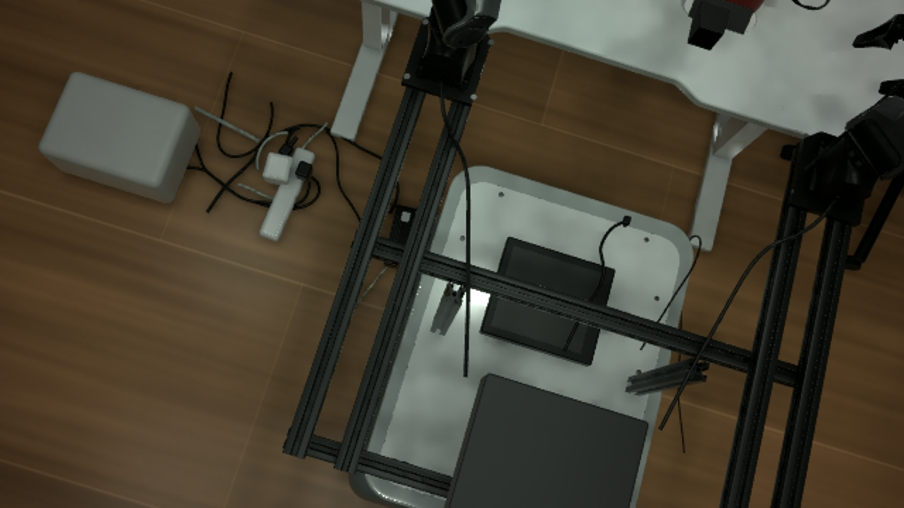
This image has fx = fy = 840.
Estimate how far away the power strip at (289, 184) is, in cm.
216.1
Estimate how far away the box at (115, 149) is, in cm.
205.8
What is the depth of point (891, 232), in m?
2.262
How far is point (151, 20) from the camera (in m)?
2.228
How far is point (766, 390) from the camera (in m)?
1.210
